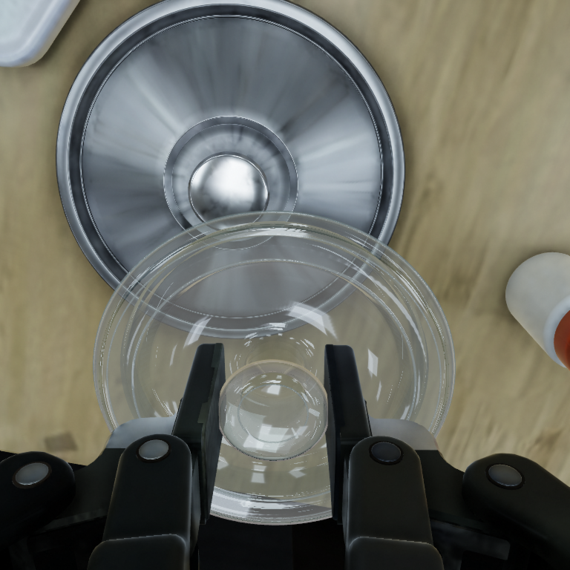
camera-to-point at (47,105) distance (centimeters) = 19.1
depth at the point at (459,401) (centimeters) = 23.6
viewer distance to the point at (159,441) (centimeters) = 9.5
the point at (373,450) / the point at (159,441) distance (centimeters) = 3.6
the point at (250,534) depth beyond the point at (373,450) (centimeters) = 113.6
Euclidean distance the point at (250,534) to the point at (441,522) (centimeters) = 125.5
